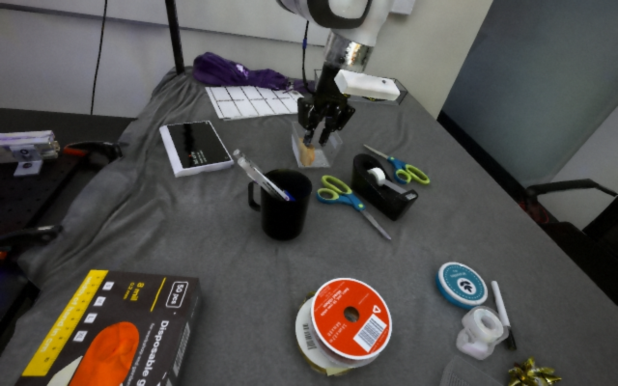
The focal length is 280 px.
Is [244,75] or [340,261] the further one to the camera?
[244,75]

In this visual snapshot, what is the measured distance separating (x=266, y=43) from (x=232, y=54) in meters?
0.130

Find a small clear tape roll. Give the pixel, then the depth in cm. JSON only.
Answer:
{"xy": [476, 340], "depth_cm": 39.9}

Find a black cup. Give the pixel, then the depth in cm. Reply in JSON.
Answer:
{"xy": [281, 216], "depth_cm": 44.7}

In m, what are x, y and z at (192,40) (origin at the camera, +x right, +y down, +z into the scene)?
(-0.407, -0.536, 0.995)

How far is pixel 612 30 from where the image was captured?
1.500m

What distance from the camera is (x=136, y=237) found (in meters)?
0.462

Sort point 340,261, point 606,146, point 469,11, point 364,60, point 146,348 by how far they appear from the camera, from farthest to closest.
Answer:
point 606,146, point 469,11, point 364,60, point 340,261, point 146,348

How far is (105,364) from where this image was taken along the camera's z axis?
0.284m

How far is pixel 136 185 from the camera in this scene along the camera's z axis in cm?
54.4

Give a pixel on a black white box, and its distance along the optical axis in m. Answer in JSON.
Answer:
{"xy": [208, 151], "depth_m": 0.641}

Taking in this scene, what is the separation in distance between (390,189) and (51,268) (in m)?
0.575

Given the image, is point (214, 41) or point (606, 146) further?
point (606, 146)

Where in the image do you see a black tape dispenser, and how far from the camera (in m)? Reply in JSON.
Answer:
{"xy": [366, 176], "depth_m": 0.595}

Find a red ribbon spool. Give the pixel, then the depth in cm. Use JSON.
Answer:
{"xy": [368, 314], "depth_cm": 35.0}

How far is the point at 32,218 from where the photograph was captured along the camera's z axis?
44.6 centimetres

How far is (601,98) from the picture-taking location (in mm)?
1541

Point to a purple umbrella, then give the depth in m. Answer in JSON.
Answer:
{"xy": [229, 73], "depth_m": 0.919}

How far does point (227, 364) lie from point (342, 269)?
217mm

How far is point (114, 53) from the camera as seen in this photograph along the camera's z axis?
99.5cm

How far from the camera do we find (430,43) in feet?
3.595

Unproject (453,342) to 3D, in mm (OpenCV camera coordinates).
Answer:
(208, 215, 411)

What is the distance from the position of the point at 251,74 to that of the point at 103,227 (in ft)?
2.305
